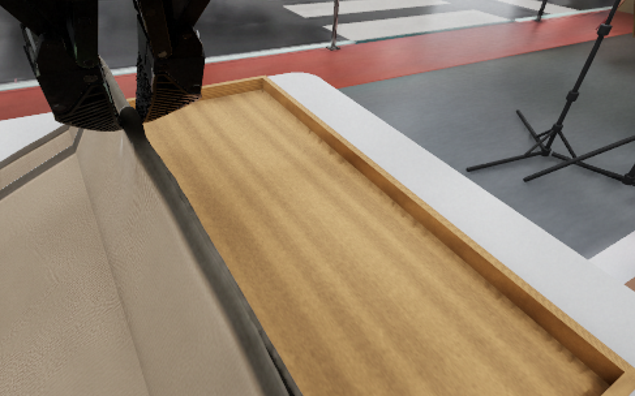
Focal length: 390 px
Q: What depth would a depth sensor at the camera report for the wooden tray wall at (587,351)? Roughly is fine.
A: 0.25 metres
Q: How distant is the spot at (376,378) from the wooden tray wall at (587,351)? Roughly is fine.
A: 0.14 metres
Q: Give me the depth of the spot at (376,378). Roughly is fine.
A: 0.24 metres
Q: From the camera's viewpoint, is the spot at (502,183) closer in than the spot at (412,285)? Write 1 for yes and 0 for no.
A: 0
